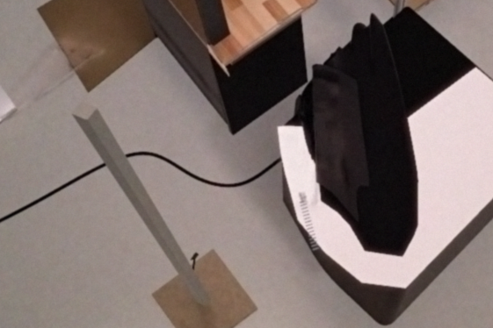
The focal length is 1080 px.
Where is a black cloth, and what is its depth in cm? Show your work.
Location: (378, 212)
Opposite edges: (334, 51), (385, 254)
Span in pixels = √((385 − 334)² + (254 − 51)²) = 209 px
True span ≈ 42.8 cm
Distance = focal length × true span / span in pixels = 1080 × 42.8 / 209 = 221.2 cm
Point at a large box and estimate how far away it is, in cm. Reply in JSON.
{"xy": [457, 97], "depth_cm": 220.8}
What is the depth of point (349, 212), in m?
2.107
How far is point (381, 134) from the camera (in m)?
2.151
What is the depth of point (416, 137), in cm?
217.7
